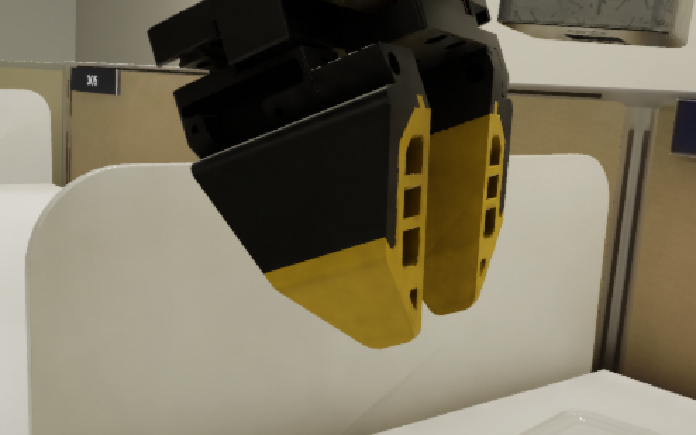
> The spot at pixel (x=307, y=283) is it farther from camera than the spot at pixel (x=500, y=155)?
no
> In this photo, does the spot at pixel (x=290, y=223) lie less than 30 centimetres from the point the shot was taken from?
yes
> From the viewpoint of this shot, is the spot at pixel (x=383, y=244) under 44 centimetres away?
yes
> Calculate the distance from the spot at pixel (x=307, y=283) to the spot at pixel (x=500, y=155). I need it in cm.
9.6
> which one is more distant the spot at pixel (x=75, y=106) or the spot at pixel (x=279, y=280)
spot at pixel (x=75, y=106)
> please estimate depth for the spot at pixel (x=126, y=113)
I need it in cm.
166.3
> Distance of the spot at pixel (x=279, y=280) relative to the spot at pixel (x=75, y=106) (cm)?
175.8
